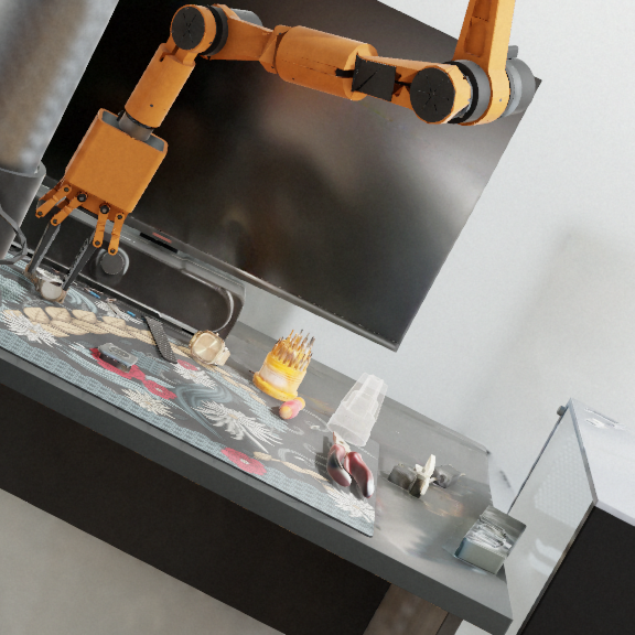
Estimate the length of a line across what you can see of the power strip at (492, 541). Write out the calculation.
True span ~ 5.0 cm
Edge pixels: (470, 528), (510, 552)
Apparent span = sqrt((510 - 470)**2 + (552 - 528)**2) = 47 px
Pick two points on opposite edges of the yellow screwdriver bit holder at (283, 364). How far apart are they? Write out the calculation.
True span ~ 8.6 cm
Edge pixels: (269, 394), (308, 335)
Apparent span = sqrt((308 - 269)**2 + (394 - 335)**2) = 71 px
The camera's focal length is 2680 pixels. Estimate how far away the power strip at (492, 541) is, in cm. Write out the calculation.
Distance = focal length * true span / apparent span = 2680 * 5.0 / 47 = 285.1 cm
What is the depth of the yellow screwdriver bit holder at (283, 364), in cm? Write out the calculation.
Distance = focal length * true span / apparent span = 2680 * 8.6 / 71 = 324.6 cm
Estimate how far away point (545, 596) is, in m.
2.880
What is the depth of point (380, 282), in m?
3.231
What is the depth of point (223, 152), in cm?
319.7
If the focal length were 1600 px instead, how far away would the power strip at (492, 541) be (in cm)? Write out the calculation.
Distance = focal length * true span / apparent span = 1600 * 5.0 / 47 = 170.2 cm
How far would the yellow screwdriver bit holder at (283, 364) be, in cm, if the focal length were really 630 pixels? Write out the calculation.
Distance = focal length * true span / apparent span = 630 * 8.6 / 71 = 76.3 cm
